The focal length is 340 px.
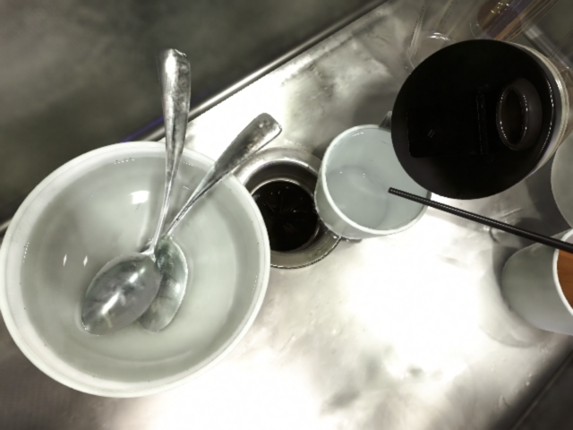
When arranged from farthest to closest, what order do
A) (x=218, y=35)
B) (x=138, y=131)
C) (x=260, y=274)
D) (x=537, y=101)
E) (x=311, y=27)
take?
1. (x=311, y=27)
2. (x=138, y=131)
3. (x=218, y=35)
4. (x=260, y=274)
5. (x=537, y=101)

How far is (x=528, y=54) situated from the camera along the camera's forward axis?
18.2 centimetres

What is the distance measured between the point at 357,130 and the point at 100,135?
0.664 ft

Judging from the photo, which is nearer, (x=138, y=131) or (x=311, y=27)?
(x=138, y=131)

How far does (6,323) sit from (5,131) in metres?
0.116

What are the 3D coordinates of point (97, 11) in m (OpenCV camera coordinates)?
(-0.105, -0.113, 0.191)

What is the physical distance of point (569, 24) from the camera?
1.200ft

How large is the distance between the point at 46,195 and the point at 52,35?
0.099 metres

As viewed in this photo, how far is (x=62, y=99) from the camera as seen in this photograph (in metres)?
0.222

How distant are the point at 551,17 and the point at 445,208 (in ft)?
0.967

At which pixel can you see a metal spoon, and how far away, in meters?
(175, 92), 0.231 meters

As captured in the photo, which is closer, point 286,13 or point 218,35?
point 218,35

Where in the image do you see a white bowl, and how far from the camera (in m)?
[148, 329], 0.227 m

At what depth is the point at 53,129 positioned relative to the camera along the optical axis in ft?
0.773

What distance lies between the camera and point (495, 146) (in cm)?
20.1

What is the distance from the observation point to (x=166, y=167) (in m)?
0.244

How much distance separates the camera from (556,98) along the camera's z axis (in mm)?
181

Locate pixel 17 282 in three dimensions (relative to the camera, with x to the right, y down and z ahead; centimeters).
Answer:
(-16.8, 4.2, 21.4)

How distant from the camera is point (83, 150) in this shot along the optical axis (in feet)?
0.891
